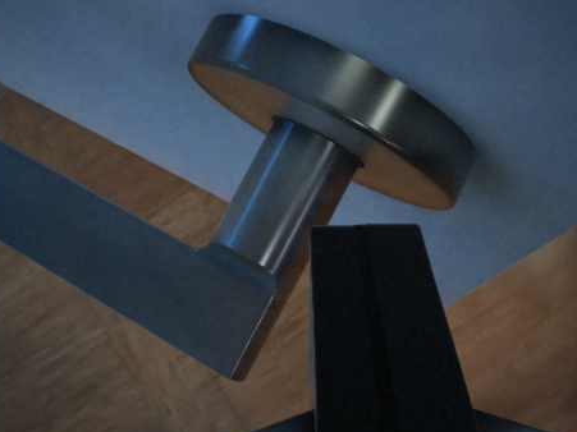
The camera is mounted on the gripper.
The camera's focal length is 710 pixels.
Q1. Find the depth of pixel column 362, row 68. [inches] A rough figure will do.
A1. Pixel column 362, row 68 sits about 5 inches away.

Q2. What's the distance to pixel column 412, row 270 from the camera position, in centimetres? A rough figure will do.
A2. About 6 centimetres from the camera.

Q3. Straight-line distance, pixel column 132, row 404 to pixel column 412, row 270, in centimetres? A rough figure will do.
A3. ~112 centimetres

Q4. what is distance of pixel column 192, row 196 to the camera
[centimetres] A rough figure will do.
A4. Around 115 centimetres.

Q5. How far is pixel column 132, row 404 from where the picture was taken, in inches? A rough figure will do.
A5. I'd estimate 44 inches.

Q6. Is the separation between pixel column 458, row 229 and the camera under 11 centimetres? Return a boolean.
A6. false

